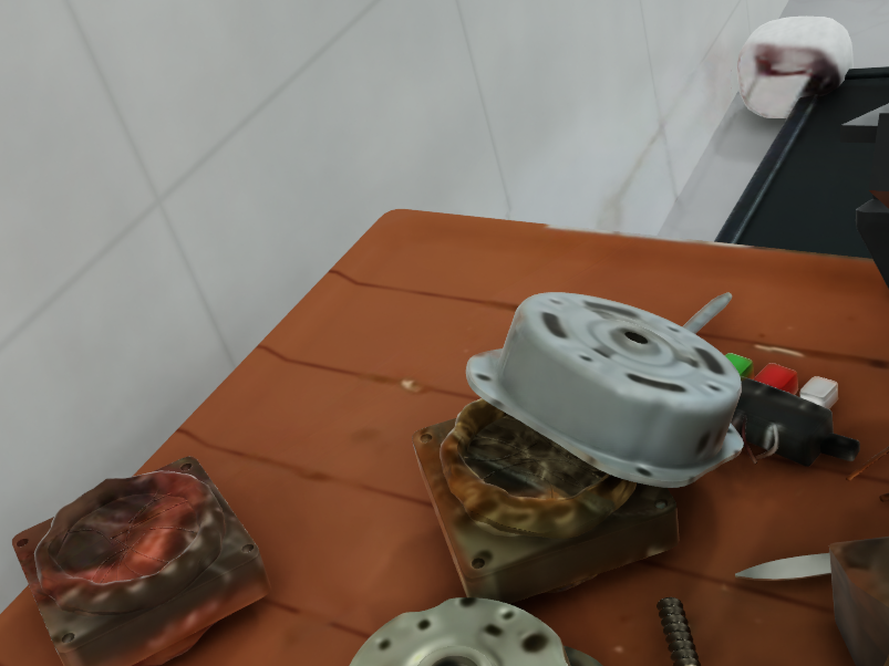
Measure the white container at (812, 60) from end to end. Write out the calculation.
True size ≈ 13.2 cm
Endpoints: (739, 91), (845, 29)
Size in pixels = √((845 - 739)² + (91 - 29)²) = 123 px
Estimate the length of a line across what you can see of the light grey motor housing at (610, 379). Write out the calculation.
True size ≈ 9.1 cm
Endpoints: (512, 319), (736, 456)
Size in pixels = √((736 - 512)² + (456 - 319)²) = 263 px
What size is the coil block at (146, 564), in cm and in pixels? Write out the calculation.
True size ≈ 7.4 cm
Endpoints: (43, 619), (236, 517)
Size in pixels = √((236 - 43)² + (619 - 517)²) = 218 px
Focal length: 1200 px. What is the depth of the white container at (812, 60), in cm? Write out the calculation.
Distance = focal length · true size / size in pixels = 1200 · 13.2 / 123 = 128.8 cm
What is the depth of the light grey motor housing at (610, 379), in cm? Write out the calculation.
Distance = focal length · true size / size in pixels = 1200 · 9.1 / 263 = 41.5 cm
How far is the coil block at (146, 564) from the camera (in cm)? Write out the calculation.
Distance = focal length · true size / size in pixels = 1200 · 7.4 / 218 = 40.7 cm
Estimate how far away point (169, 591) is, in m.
0.415
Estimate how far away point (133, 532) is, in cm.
43.9
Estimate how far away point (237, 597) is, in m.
0.431
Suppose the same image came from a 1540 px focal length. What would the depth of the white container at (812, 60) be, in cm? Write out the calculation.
Distance = focal length · true size / size in pixels = 1540 · 13.2 / 123 = 165.3 cm
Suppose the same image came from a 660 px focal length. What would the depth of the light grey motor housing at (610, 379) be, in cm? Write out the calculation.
Distance = focal length · true size / size in pixels = 660 · 9.1 / 263 = 22.8 cm
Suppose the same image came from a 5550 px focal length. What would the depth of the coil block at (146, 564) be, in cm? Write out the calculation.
Distance = focal length · true size / size in pixels = 5550 · 7.4 / 218 = 188.4 cm
